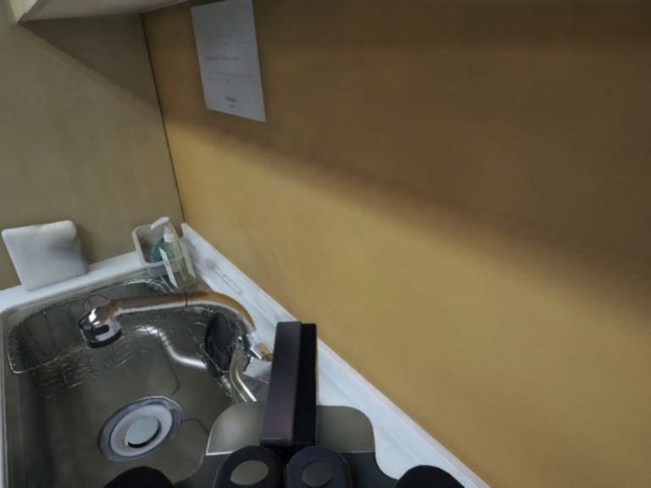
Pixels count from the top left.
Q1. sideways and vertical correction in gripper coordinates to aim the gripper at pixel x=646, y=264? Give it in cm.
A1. 26.7 centimetres right, 11.1 centimetres down

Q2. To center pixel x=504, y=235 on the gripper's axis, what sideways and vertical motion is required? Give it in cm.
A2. 19.5 centimetres right, 14.3 centimetres down

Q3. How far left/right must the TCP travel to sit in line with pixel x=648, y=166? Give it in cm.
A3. 25.3 centimetres right

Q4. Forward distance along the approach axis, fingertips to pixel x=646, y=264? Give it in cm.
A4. About 20.5 centimetres

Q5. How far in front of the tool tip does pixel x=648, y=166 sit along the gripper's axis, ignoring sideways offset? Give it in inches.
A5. About 8.9 inches

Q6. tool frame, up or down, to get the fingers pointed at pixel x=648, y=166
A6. Down

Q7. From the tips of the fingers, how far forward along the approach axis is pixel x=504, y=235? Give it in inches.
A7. About 12.1 inches

